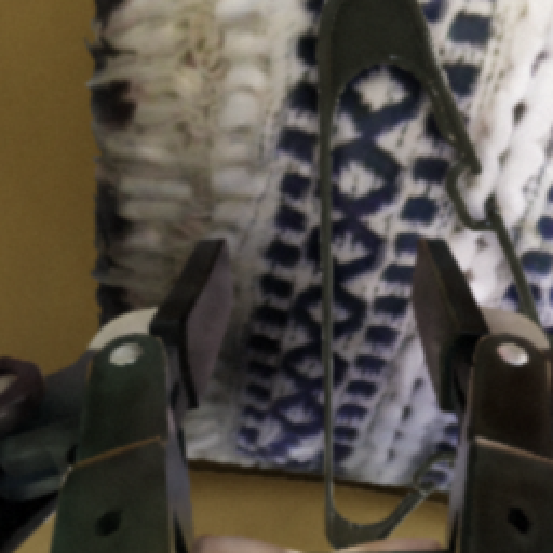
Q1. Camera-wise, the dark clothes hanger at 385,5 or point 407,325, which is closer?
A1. the dark clothes hanger at 385,5

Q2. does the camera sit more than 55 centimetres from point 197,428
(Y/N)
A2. N

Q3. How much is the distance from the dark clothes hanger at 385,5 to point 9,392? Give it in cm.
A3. 18.2 centimetres

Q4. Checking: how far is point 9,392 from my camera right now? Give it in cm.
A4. 7.7 centimetres

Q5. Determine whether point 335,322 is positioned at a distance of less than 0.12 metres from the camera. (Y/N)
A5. N

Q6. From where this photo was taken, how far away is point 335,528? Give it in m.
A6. 0.374 metres

